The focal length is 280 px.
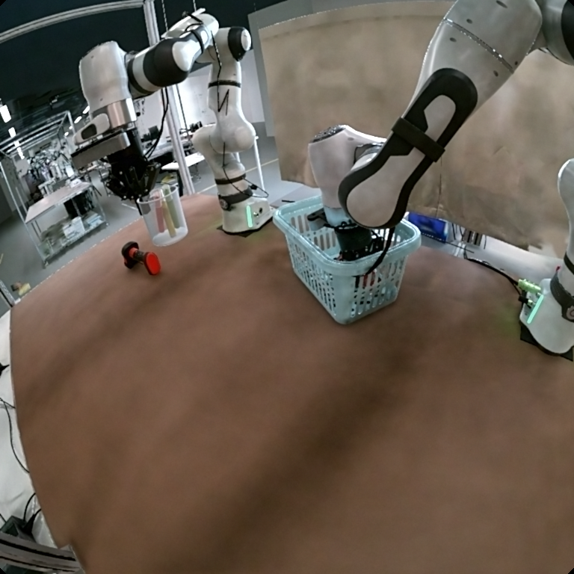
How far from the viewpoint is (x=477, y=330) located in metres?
0.513

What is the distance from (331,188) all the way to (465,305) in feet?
1.430

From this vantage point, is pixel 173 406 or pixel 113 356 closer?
pixel 173 406

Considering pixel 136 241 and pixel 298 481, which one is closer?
pixel 298 481

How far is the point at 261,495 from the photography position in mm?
337

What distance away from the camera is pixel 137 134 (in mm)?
409

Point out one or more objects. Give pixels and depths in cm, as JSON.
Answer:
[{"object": "translucent plastic cup", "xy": [165, 211], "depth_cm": 48.2}, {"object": "blue basket", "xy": [329, 265], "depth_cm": 46.2}]

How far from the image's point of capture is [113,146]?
33.9 cm

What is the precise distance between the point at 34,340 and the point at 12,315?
390mm

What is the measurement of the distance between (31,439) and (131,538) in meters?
0.387

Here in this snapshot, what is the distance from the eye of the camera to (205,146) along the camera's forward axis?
0.809 metres

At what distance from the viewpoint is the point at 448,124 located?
0.231 meters

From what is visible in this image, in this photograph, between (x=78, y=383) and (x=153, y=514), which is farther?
(x=78, y=383)

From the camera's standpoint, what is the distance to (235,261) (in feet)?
2.769

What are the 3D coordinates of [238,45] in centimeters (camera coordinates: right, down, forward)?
(-14.1, -69.4, 57.2)

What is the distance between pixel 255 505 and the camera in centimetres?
32.4

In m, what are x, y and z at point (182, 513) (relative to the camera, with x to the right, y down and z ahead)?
(-0.165, 0.358, 0.313)

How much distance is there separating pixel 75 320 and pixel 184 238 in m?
0.524
